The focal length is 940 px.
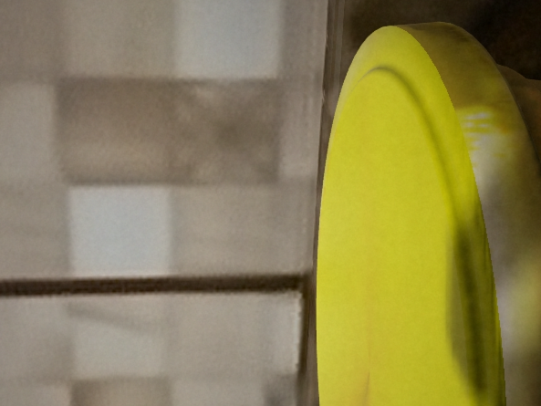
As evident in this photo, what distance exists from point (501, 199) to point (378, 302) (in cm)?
4.7

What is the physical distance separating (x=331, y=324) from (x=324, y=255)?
0.02 metres

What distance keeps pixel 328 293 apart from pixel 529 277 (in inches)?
3.57

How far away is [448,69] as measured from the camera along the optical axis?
126mm

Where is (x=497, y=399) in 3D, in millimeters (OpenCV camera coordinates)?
(26, 22, 106)

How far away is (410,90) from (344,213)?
0.05 meters

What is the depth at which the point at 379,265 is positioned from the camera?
0.15 meters

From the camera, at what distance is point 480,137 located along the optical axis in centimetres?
11.6

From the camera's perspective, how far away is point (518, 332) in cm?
10.5

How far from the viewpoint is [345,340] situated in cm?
18.0

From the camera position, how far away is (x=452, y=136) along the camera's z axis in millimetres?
121

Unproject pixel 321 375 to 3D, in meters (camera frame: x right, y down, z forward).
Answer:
(0.011, 0.038, 0.205)

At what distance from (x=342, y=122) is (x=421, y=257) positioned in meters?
0.06

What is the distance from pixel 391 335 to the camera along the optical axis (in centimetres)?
14.6

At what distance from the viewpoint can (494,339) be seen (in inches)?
4.21

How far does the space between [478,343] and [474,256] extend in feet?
0.03

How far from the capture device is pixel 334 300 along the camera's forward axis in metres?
0.19

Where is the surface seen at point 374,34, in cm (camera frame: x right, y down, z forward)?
(1.8, -2.9, 16.0)
